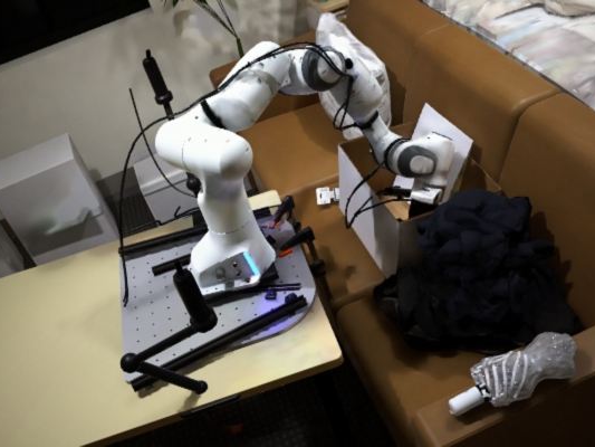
As the crow flies, the dark jersey seen at column 490, row 255 to the folding umbrella seen at column 554, row 363 is 0.34 metres.
Relative to the camera, the folding umbrella seen at column 554, row 363 sits at a depth of 1.31 metres.
The scene depth at the dark jersey seen at column 490, row 255 is 1.59 metres.
Judging by eye, the spot at column 401, row 110 is 2.43 metres from the camera.
From the camera's viewpoint, the farther of the spot at column 332, row 104 and the spot at column 479, row 129 is the spot at column 332, row 104.
Seen from the camera, the spot at column 147, row 218 lies at a depth of 3.38 metres.
Between the spot at column 18, row 225 and the spot at column 414, row 348, the nearer to the camera turns out to be the spot at column 414, row 348.
From where the picture was taken, the spot at column 482, row 414 is about 1.33 metres away.
